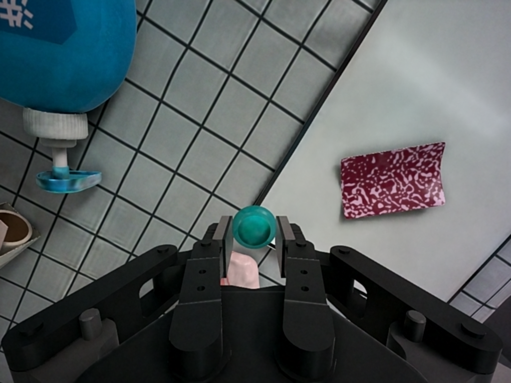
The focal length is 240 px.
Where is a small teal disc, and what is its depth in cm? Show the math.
Location: (258, 222)
Edges: (254, 205), (254, 248)
Size in pixels = 248 − 205 = 43 px
True size ≈ 2.8 cm
Depth = focal length × true size / size in pixels = 240 × 2.8 / 43 = 15.6 cm
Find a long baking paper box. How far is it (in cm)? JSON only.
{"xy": [34, 235], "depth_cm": 23.2}
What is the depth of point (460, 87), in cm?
19.4
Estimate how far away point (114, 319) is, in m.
0.082
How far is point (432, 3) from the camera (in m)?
0.179
